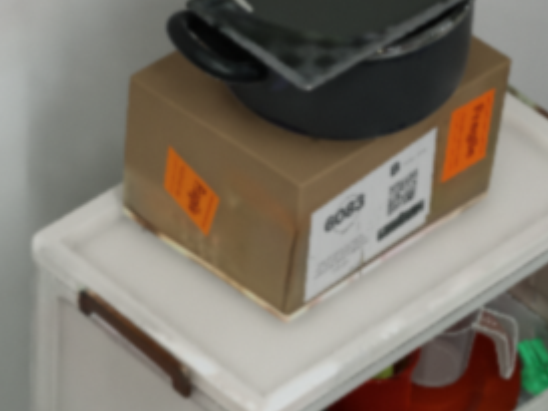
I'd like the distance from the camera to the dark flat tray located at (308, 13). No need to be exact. 325 cm from the camera.
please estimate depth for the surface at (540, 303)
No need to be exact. I'd estimate 371 cm.
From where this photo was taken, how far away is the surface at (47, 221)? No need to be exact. Maybe 368 cm.
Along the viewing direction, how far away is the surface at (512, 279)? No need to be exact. Its depth is about 346 cm.
